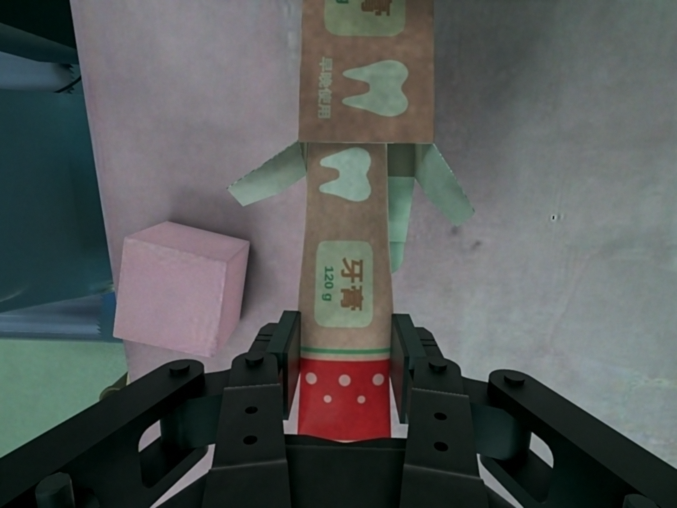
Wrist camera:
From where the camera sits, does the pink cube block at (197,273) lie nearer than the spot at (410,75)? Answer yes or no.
no
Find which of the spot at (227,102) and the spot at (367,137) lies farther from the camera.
spot at (227,102)
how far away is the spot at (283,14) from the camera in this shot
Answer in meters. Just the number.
0.288
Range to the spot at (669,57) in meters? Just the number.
0.286
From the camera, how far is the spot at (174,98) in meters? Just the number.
0.304
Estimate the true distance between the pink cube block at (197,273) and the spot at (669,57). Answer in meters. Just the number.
0.354
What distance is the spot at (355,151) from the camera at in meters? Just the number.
0.143
